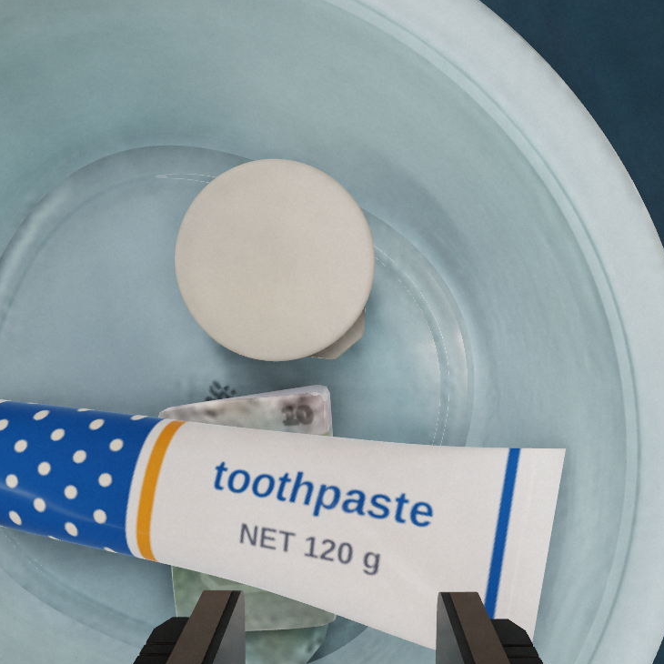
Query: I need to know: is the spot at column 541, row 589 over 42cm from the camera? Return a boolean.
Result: false
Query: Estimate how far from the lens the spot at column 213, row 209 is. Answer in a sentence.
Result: From where the picture was taken, the spot at column 213, row 209 is about 23.8cm away.
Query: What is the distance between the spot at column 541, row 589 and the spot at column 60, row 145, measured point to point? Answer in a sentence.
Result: The spot at column 541, row 589 and the spot at column 60, row 145 sit about 19.4cm from each other.
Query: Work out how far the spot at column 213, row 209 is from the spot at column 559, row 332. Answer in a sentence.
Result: The spot at column 213, row 209 and the spot at column 559, row 332 are 9.8cm apart.
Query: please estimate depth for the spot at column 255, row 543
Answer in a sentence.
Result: The distance from the camera to the spot at column 255, row 543 is 22.6cm.
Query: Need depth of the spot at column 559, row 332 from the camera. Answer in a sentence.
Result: From the viewpoint of this photo, the spot at column 559, row 332 is 22.5cm away.
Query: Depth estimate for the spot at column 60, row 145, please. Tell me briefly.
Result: The depth of the spot at column 60, row 145 is 27.5cm.
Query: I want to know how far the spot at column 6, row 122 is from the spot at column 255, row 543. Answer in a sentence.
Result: A string stretched from the spot at column 6, row 122 to the spot at column 255, row 543 would measure 13.8cm.
